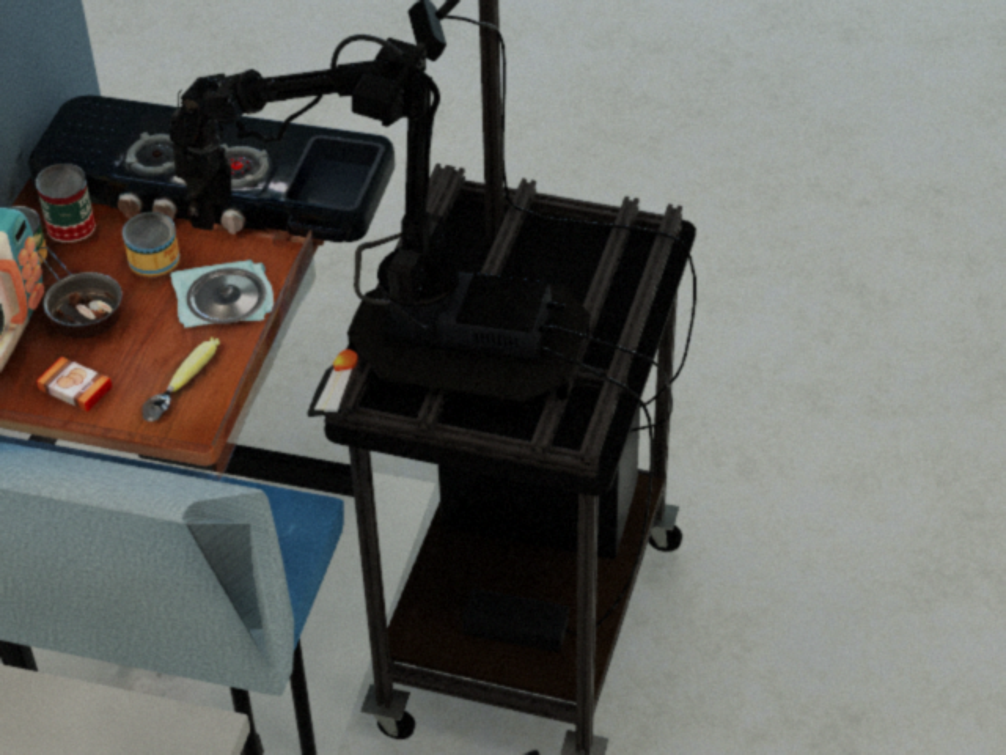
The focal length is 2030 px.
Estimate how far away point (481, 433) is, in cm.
241.3
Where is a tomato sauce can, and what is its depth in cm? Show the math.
Position in the image: (60, 216)
Edges: (56, 165), (75, 240)
Apparent span = sqrt((75 - 56)^2 + (240 - 165)^2) = 77 px
Physical span ≈ 9.9 cm
Depth = focal length * physical span / apparent span = 2030 * 9.9 / 77 = 261.0 cm
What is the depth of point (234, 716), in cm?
207.1
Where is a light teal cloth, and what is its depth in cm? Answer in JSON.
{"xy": [187, 316], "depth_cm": 252.3}
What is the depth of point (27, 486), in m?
2.18
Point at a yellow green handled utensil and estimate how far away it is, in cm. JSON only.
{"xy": [194, 360], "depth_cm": 244.8}
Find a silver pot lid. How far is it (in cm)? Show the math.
Position in the image: (241, 302)
Edges: (187, 295), (265, 295)
Apparent span = 265 - 187 = 78 px
Physical span ≈ 9.8 cm
Depth = focal length * physical span / apparent span = 2030 * 9.8 / 78 = 255.1 cm
